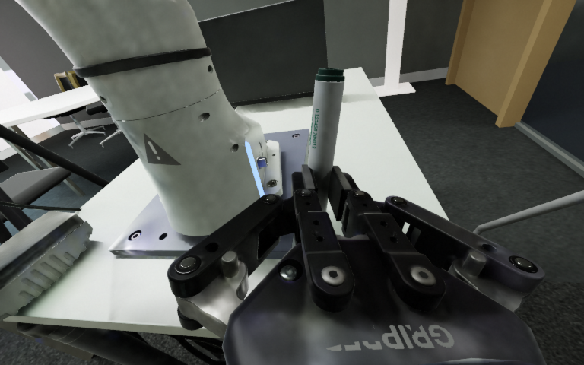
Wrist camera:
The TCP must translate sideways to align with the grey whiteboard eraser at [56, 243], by thirty-one centimetres left.
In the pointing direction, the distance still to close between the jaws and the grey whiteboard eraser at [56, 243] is eight centimetres.
